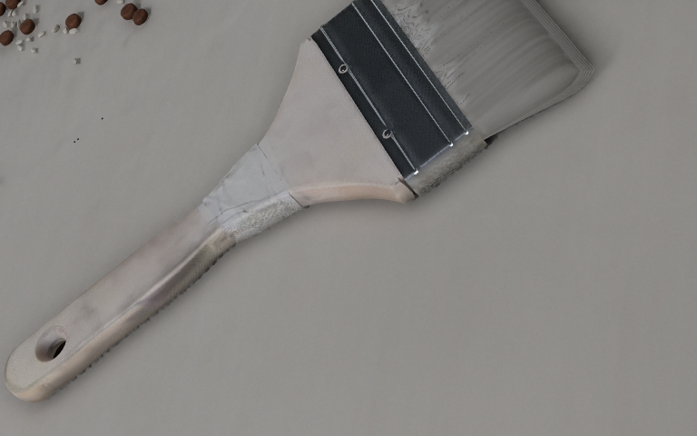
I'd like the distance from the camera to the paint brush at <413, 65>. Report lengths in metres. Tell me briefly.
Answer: Estimated at 0.524m.
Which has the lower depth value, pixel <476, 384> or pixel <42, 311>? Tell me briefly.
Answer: Pixel <476, 384> is closer.
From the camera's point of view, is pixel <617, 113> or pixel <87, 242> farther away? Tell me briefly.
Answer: Pixel <87, 242> is deeper.
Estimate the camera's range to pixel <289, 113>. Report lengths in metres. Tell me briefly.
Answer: Around 0.545m.
